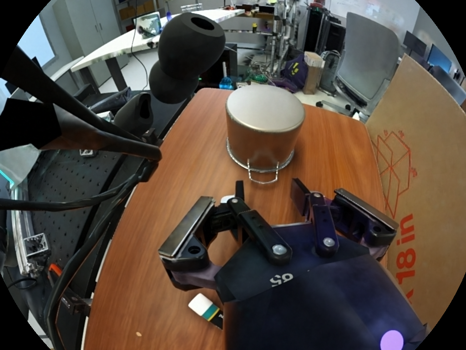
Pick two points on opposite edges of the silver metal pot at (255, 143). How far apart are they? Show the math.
Actual size ≈ 8.0 cm
Edge pixels: (226, 122), (295, 143)
Apparent size = √((295 - 226)² + (143 - 122)²) = 72 px
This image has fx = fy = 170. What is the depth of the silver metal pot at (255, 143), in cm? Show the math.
Depth = focal length × actual size / apparent size = 170 × 8.0 / 72 = 18.9 cm
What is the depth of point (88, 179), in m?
0.223
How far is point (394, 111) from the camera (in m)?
0.182
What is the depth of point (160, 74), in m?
0.044
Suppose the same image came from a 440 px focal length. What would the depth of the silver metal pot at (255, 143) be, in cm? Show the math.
Depth = focal length × actual size / apparent size = 440 × 8.0 / 72 = 48.9 cm
